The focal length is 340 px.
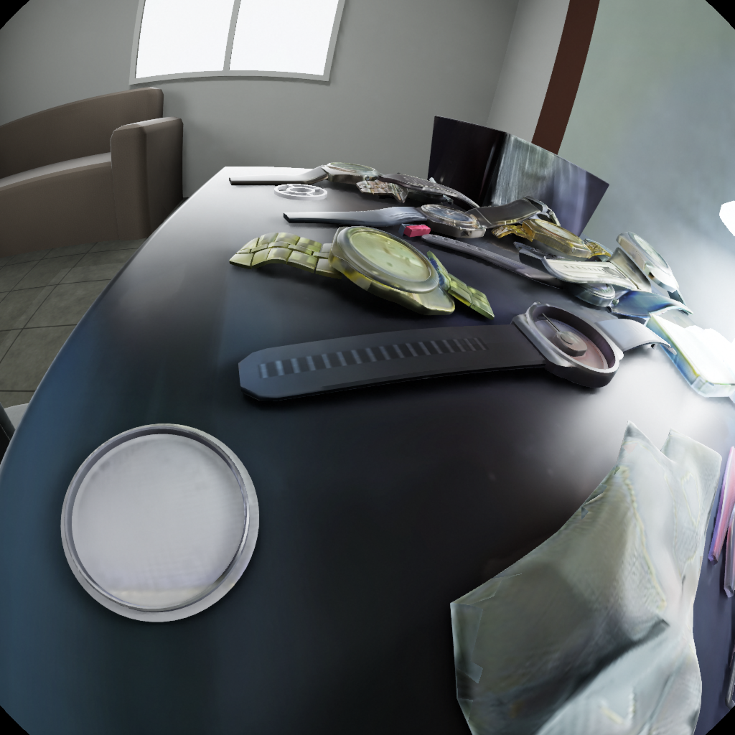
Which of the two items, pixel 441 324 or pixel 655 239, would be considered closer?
pixel 441 324

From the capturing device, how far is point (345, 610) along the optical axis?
0.051 meters

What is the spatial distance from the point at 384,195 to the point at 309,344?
8.29 inches

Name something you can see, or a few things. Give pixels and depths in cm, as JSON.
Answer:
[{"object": "white spoked ring", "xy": [289, 192], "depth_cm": 22.3}, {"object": "dark dial watch", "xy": [474, 219], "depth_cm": 21.6}, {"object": "white box", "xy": [708, 383], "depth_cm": 13.2}, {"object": "crumpled white tissue", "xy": [619, 594], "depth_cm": 4.3}, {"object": "dark grey watch", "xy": [329, 370], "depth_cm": 8.8}, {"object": "gold watch", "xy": [392, 260], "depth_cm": 12.9}]

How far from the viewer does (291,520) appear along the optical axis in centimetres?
6.3

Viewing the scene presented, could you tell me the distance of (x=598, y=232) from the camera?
0.384m

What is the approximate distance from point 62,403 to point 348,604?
3.43 inches

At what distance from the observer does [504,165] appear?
0.241m

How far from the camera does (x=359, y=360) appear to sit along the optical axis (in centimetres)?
9.3

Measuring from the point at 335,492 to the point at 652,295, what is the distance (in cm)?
25.5

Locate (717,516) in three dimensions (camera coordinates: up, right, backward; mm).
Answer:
(-55, 130, -71)

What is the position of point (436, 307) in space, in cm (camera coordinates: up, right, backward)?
(2.2, 2.5, -12.3)

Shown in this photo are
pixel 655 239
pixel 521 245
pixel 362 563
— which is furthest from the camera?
pixel 655 239

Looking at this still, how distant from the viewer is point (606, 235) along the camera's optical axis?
37.1 centimetres

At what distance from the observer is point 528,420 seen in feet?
0.316

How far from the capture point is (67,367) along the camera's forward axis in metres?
0.076

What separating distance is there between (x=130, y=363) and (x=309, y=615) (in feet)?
0.266
